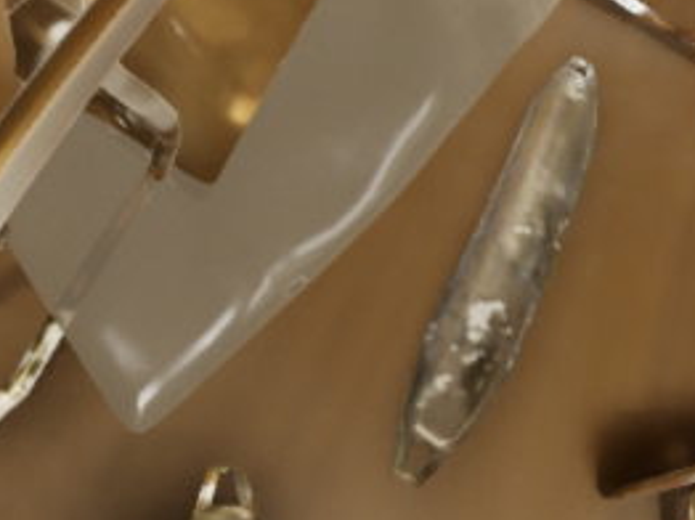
depth of the spot at (248, 423) (millimeters) ... 117
the spot at (192, 128) range from camera (millimeters) ... 107
camera-to-spot at (364, 436) distance (millimeters) ... 120
the spot at (566, 447) depth value (millimeters) ... 126
